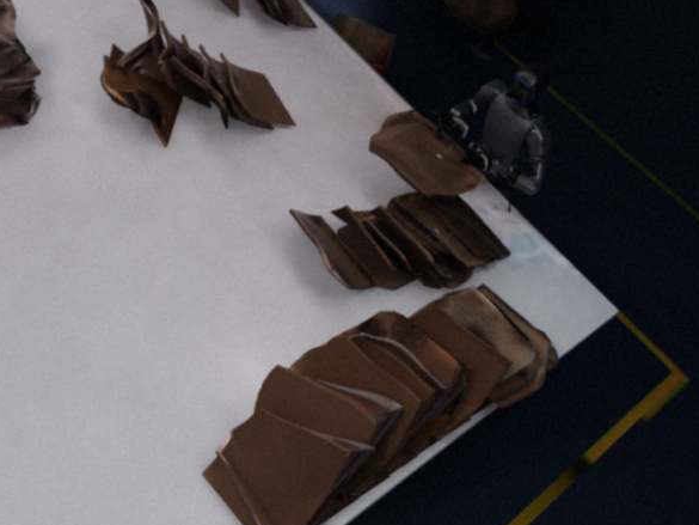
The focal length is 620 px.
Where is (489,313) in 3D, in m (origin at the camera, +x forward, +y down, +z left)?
(1.887, 0.157, -0.427)

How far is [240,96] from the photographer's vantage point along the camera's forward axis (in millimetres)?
2390

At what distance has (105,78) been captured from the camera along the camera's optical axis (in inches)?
88.81

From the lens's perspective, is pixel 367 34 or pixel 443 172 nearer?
pixel 443 172

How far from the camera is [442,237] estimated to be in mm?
2179

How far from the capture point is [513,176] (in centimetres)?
240.8

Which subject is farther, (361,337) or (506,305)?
(506,305)

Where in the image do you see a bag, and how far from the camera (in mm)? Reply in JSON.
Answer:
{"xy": [416, 145], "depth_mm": 2316}

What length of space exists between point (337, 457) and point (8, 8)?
2.035 m

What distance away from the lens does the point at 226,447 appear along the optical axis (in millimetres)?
1578

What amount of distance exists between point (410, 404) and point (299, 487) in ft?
1.130

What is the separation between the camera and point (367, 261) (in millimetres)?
2163

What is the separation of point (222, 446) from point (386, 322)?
56.0 cm

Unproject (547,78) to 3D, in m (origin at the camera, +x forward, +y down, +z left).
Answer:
(2.255, -0.670, -0.723)

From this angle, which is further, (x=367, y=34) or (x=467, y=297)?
(x=367, y=34)

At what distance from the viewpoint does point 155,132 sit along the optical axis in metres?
2.267

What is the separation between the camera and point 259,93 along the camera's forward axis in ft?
8.392

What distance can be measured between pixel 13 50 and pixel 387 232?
142.7 centimetres
